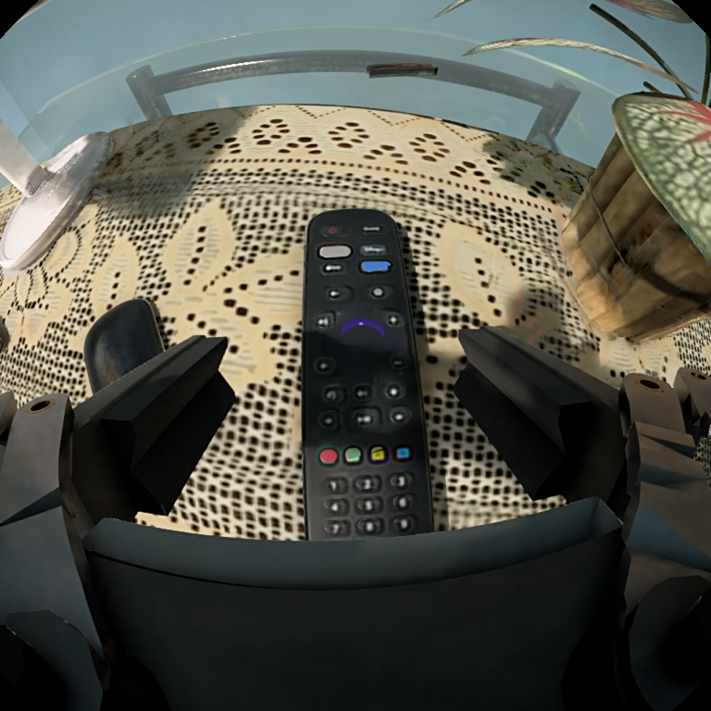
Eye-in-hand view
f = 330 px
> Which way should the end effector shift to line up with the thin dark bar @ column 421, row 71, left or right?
right
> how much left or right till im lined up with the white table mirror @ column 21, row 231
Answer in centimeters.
28.8cm left
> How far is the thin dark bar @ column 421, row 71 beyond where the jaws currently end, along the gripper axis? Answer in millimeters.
197mm
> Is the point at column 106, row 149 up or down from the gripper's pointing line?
up
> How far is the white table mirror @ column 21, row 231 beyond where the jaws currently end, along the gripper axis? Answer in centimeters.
10.3cm
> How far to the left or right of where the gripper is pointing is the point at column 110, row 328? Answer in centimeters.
12.6cm left
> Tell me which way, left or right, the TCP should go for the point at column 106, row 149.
left
